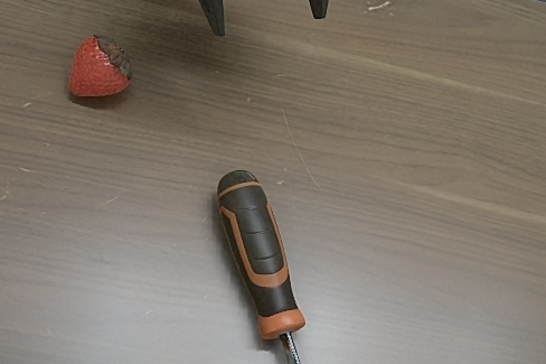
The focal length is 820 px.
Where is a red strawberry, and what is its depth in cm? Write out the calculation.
Pixel: (94, 63)
Edges: (100, 34), (100, 94)
Size in pixels = 94 - 34 = 60 px
Physical size ≈ 4.3 cm
Depth = focal length * physical size / size in pixels = 820 * 4.3 / 60 = 58.8 cm
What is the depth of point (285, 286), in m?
0.566
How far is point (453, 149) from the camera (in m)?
0.668
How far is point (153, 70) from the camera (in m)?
0.638
